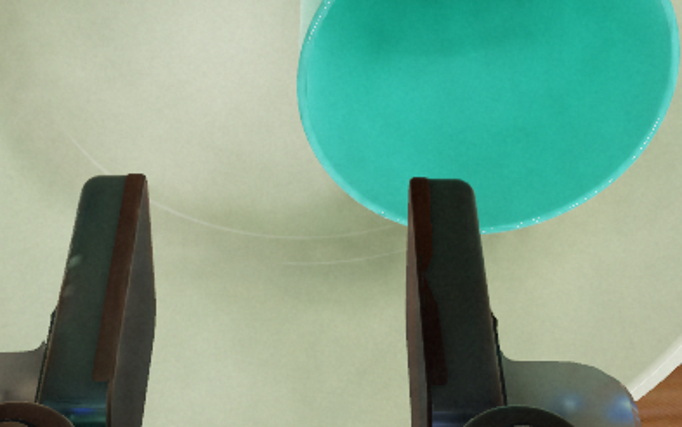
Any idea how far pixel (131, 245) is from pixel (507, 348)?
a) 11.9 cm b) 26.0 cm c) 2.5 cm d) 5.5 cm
a)
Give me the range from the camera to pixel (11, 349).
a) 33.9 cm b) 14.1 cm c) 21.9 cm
c)
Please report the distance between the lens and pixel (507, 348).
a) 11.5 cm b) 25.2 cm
b)
